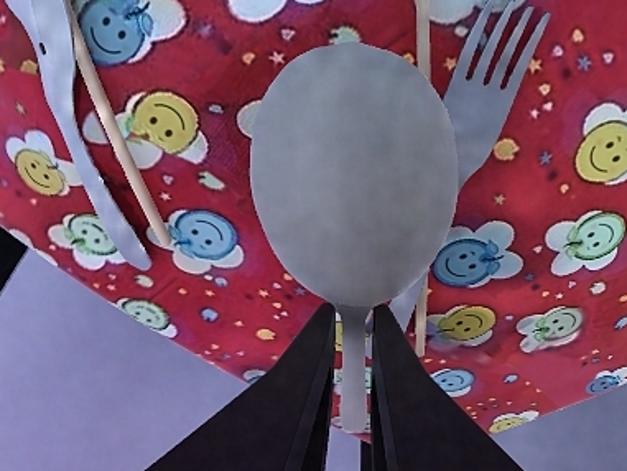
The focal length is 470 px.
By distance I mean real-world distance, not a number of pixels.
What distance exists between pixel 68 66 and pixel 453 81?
12.7 centimetres

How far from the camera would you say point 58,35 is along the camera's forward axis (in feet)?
0.428

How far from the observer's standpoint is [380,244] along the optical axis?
6.8cm

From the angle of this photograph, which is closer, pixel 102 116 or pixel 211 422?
pixel 211 422

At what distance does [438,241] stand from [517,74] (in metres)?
0.089

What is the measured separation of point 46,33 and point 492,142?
6.14 inches

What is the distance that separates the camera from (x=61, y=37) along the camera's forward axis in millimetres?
131

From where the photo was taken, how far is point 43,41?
13.2cm

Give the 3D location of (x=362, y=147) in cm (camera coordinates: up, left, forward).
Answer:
(1.1, -0.6, 5.7)

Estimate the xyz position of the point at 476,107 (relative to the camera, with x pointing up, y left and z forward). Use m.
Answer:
(0.042, -0.052, 0.142)

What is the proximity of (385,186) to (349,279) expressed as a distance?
22 mm

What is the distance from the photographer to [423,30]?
4.94 inches

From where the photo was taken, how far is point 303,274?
83 millimetres

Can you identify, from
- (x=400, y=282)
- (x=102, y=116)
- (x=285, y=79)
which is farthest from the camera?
(x=102, y=116)

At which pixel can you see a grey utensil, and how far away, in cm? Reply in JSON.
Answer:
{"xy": [40, 20], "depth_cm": 12.6}

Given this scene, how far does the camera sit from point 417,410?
61 mm

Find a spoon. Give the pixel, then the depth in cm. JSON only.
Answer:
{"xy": [325, 208], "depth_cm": 6.4}

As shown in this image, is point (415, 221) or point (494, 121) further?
point (494, 121)

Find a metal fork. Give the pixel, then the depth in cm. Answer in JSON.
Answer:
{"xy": [474, 102], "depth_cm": 14.1}

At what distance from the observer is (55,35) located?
0.130 meters
